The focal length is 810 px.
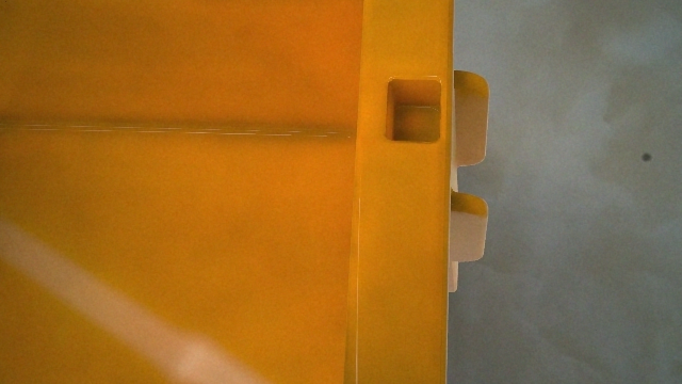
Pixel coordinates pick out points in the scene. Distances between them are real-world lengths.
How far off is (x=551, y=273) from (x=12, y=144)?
0.165 meters

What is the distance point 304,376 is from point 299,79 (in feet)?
0.186

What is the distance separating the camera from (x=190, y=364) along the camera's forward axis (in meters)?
0.160

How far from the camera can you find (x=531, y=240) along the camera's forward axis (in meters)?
0.261

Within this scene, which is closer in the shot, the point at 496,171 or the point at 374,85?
the point at 374,85

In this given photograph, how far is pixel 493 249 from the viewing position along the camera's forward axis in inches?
10.32

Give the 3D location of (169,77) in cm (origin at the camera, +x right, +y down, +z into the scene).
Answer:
(-3.1, -2.1, 14.8)

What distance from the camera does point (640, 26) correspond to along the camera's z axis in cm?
27.0

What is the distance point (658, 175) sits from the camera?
259mm

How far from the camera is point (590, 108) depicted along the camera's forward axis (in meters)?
0.267

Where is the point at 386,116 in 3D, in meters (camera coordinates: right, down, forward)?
(0.005, -0.008, 0.086)

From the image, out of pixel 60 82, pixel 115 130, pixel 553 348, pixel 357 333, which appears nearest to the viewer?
pixel 357 333

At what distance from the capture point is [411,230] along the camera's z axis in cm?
8.2

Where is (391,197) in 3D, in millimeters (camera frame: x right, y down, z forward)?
(5, 1, 83)

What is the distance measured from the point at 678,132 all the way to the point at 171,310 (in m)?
0.178

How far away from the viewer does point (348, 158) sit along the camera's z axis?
0.544 ft

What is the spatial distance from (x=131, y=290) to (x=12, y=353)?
1.11 inches

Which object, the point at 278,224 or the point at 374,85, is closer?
the point at 374,85

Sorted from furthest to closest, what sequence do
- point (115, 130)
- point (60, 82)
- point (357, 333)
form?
point (115, 130) → point (60, 82) → point (357, 333)

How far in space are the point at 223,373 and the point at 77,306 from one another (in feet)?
0.114

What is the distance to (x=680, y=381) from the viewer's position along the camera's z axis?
24.5 cm

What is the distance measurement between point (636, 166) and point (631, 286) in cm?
3.9

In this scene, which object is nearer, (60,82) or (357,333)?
(357,333)
